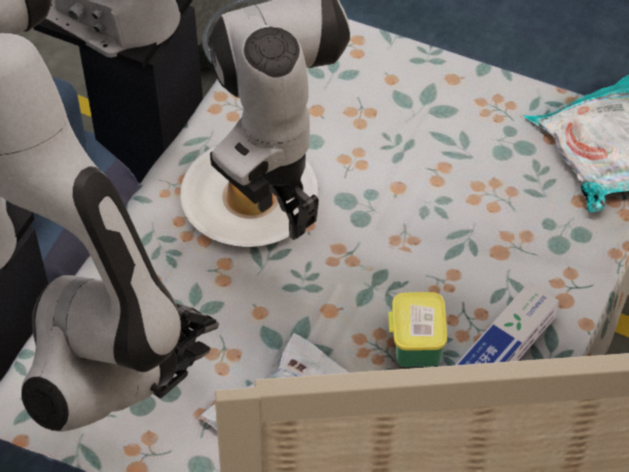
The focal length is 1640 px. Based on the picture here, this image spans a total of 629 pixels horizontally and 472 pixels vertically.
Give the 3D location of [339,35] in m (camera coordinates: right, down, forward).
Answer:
(0.032, -0.257, 2.107)

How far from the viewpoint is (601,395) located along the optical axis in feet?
3.660

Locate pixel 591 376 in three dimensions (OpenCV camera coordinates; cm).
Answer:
(18.5, 9.4, 109.3)

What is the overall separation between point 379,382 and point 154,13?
5.213ft

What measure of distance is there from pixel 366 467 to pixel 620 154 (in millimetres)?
1346

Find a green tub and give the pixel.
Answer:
[428, 355]

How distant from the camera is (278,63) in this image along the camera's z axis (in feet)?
6.586

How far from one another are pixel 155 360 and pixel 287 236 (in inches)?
20.68

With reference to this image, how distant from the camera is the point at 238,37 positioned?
2.060 metres

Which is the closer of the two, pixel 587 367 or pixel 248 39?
pixel 587 367

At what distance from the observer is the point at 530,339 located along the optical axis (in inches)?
89.21

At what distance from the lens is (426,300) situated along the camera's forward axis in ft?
7.413

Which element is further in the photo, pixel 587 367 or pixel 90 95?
pixel 90 95

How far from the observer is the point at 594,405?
114.0cm

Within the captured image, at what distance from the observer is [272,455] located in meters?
1.163

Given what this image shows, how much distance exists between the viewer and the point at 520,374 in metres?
1.092

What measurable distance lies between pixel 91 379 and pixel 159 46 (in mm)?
847
